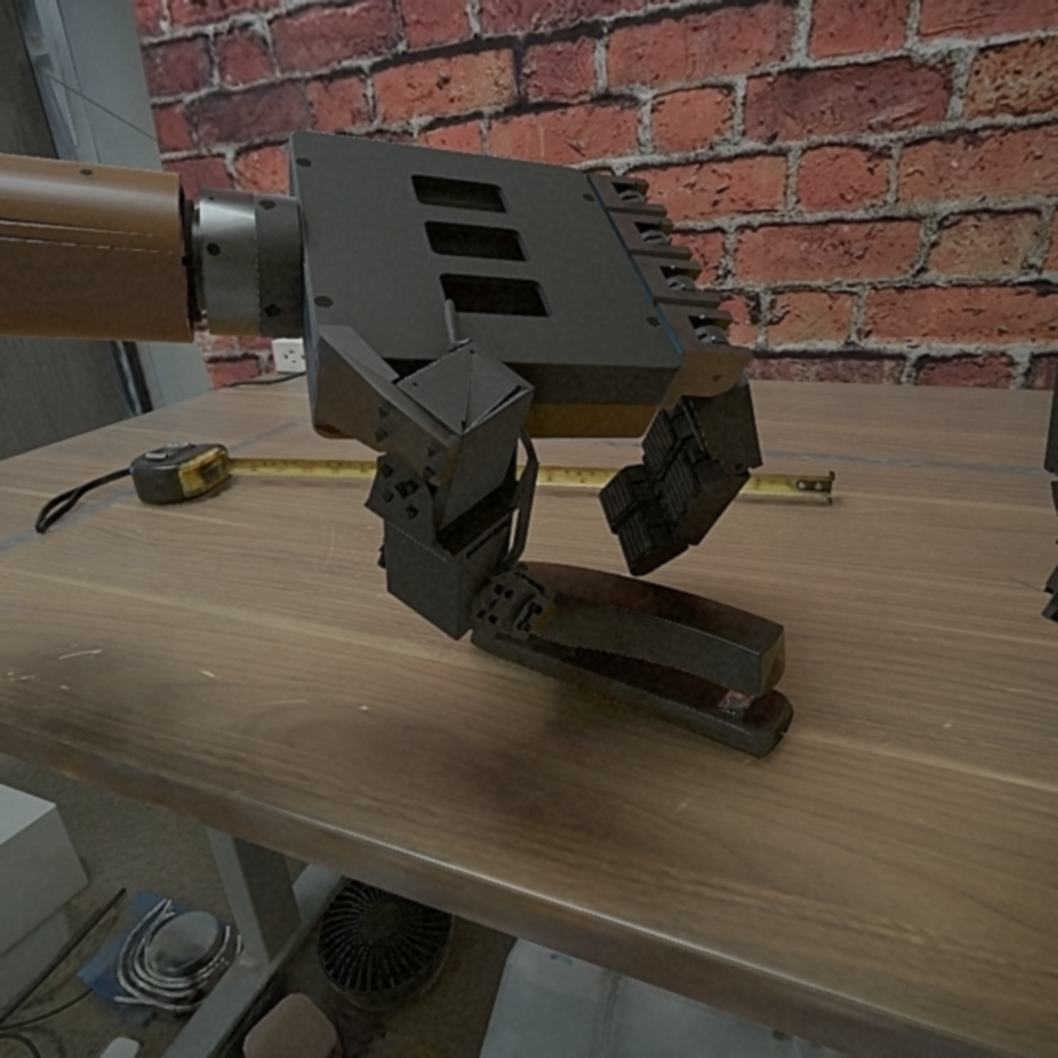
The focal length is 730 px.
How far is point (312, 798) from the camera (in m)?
0.289
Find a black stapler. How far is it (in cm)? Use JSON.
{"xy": [734, 657], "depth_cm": 28.8}
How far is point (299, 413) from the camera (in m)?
0.833
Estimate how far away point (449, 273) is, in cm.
23.8
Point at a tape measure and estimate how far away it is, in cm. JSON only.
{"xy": [181, 482], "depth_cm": 58.3}
